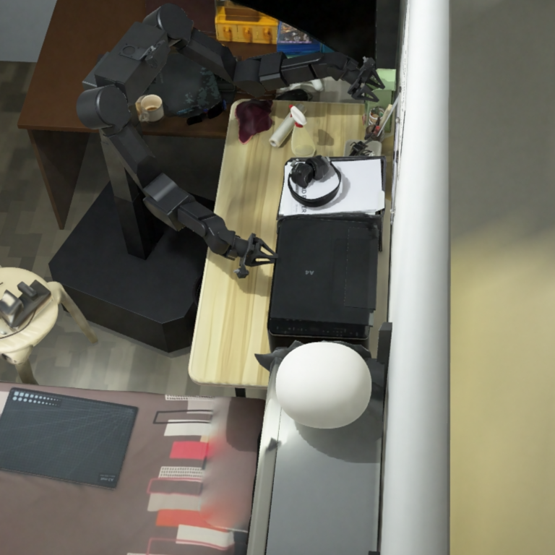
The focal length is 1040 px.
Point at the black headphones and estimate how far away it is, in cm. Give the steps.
Pixel: (304, 170)
Opposite edges: (288, 187), (340, 176)
Size in pixels = √((340 - 288)² + (187 - 176)²) = 53 px
Physical size ≈ 17.3 cm
Distance from the camera = focal length · physical size / size in pixels = 1040 · 17.3 / 53 = 339.5 cm
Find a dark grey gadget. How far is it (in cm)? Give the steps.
Pixel: (37, 292)
Opposite edges: (2, 295), (31, 320)
Size in pixels = √((31 - 2)² + (320 - 295)²) = 38 px
Physical size ≈ 13.1 cm
Distance from the camera = focal length · physical size / size in pixels = 1040 · 13.1 / 38 = 358.5 cm
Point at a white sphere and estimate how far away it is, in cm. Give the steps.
Pixel: (327, 381)
Opposite edges: (276, 385), (371, 385)
Size in pixels = 371 - 276 = 95 px
Physical size ≈ 24.5 cm
Distance from the camera = focal length · physical size / size in pixels = 1040 · 24.5 / 95 = 268.2 cm
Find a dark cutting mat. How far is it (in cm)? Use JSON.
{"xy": [69, 443], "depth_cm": 343.5}
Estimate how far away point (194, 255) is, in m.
4.059
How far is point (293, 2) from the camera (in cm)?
376.7
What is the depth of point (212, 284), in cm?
336.9
